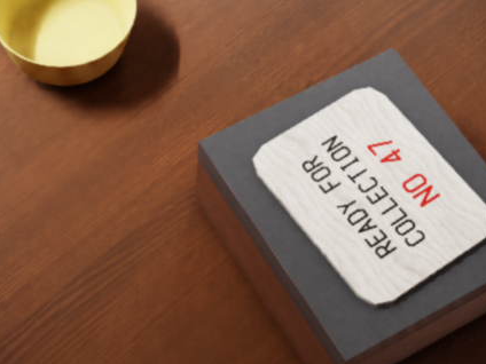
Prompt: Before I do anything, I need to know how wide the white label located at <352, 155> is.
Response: about 14.4 cm

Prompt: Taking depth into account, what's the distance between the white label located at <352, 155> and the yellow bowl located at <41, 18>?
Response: about 31.1 cm

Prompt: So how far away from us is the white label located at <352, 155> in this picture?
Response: about 81.3 cm

